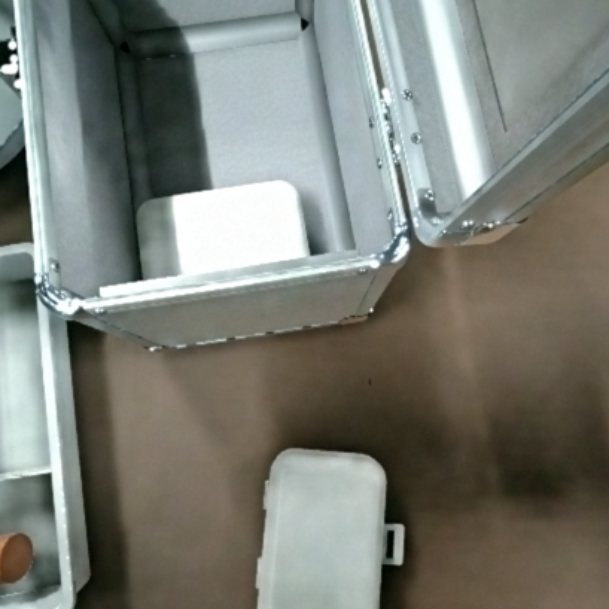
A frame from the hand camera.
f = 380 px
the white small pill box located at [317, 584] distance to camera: 201 millimetres.
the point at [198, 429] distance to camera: 264 millimetres.
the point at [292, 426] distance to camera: 264 millimetres.
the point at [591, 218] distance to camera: 306 millimetres.
